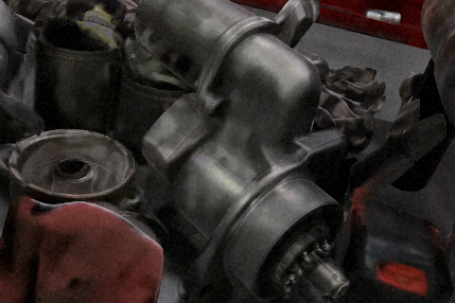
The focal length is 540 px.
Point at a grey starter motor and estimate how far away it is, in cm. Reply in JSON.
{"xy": [269, 233], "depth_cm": 30.9}
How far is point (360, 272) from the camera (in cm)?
34.3
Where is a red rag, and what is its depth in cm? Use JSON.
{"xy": [39, 260], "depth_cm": 31.1}
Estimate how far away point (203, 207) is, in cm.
34.7
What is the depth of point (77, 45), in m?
0.477
